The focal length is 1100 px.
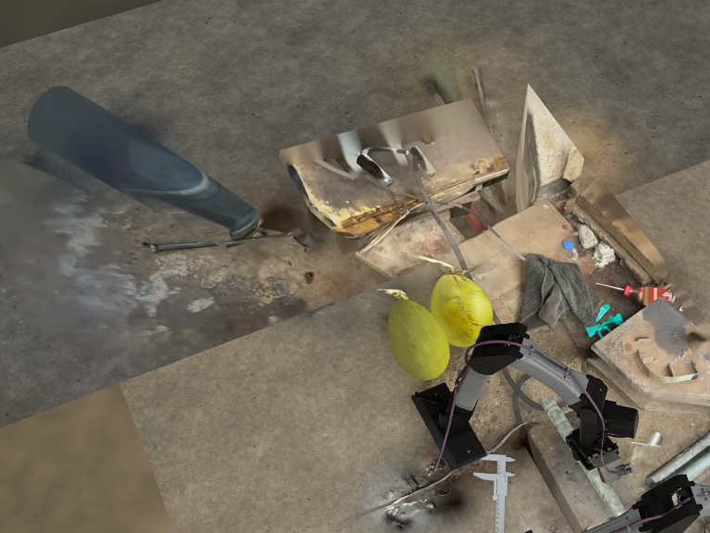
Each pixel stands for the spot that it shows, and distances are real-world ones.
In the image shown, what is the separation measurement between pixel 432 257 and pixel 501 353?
82.2cm

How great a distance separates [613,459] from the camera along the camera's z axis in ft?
8.099

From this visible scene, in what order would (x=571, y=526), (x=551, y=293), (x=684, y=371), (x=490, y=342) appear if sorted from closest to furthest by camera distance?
(x=490, y=342) → (x=571, y=526) → (x=684, y=371) → (x=551, y=293)

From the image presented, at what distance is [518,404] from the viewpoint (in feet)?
9.277

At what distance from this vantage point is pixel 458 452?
105.58 inches

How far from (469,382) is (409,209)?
0.707 meters

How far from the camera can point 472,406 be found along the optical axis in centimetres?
258.4

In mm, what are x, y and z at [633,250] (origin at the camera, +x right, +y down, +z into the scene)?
(787, -46, 3099)

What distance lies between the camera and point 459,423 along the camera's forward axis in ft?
8.800

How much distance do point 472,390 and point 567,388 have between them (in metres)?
0.247

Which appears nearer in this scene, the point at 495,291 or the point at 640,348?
the point at 640,348

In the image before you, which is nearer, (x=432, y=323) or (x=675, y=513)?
(x=675, y=513)

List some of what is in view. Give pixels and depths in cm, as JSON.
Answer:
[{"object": "beige-brown slab", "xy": [674, 342], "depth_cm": 285.2}, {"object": "silver vernier caliper", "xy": [500, 511], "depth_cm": 265.9}, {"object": "yellow-green fruit", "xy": [456, 297], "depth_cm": 287.7}, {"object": "grey cloth rag", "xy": [544, 296], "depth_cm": 300.5}]

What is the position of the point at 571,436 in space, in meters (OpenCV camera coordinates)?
(0.503, 0.393, 2.548)

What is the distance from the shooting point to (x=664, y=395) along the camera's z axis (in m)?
2.774

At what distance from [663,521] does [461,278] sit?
2.980 feet

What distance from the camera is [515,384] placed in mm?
2844

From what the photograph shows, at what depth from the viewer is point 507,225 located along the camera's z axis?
3.199 metres
